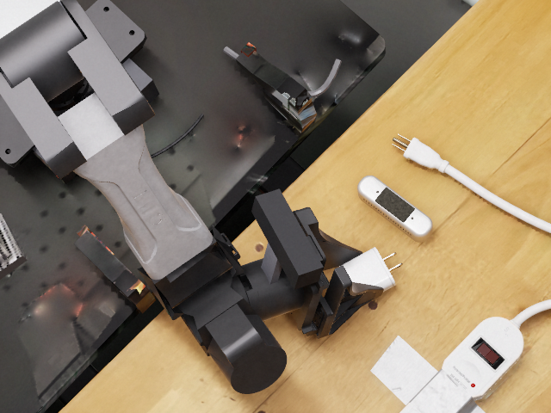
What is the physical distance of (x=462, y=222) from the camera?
1452 mm

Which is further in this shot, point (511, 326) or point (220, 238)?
point (511, 326)

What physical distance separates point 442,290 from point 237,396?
0.767 feet

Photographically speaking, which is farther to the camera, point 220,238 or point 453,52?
point 453,52

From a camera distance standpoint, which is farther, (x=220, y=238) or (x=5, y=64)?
(x=220, y=238)

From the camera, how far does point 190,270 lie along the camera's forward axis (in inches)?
49.05

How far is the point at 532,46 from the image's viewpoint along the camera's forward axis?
1.499 m

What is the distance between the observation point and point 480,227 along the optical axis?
1449 millimetres

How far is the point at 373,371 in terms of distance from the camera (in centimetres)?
141.7

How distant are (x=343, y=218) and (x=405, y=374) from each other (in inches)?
6.88

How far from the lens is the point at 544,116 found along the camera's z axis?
4.842ft

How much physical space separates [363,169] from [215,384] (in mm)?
272

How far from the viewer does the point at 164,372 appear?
143.8 cm

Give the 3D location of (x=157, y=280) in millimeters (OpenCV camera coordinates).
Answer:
(-103, 65, 1228)

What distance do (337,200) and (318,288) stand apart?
182mm

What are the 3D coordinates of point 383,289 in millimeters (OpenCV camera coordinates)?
(108, 83, 1414)

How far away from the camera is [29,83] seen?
107.9 centimetres
